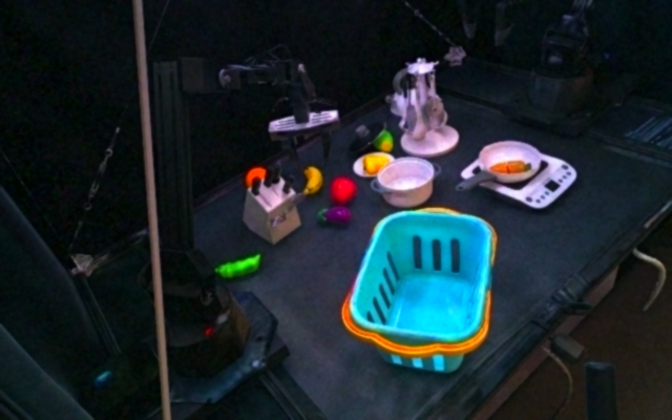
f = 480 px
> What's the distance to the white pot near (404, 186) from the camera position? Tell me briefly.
105.4 cm or so.
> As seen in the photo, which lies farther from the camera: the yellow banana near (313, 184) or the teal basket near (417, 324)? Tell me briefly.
Farther: the yellow banana
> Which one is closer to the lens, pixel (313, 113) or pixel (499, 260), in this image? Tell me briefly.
Pixel (499, 260) is the nearer one.
